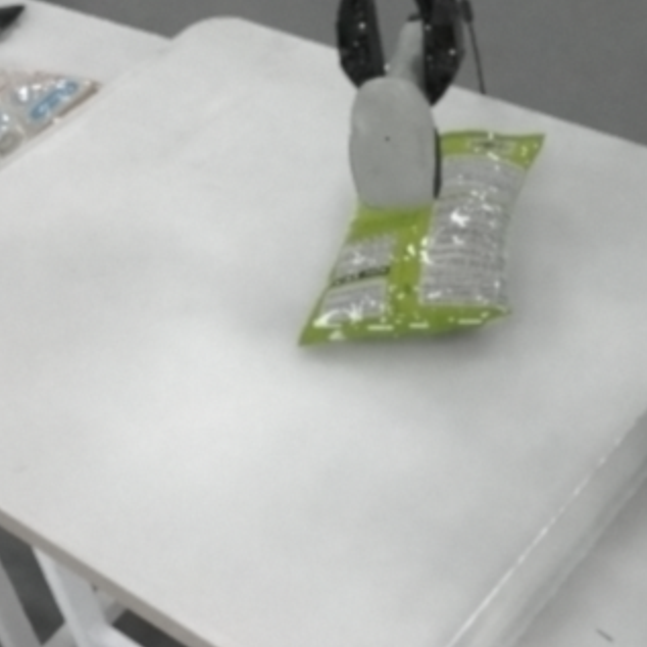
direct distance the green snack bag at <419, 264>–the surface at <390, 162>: 0.097 metres
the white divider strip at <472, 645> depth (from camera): 0.925 metres
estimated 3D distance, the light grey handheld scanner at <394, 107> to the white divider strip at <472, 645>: 0.390 metres
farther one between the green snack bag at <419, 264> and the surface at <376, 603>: the green snack bag at <419, 264>
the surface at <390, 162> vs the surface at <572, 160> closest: the surface at <390, 162>
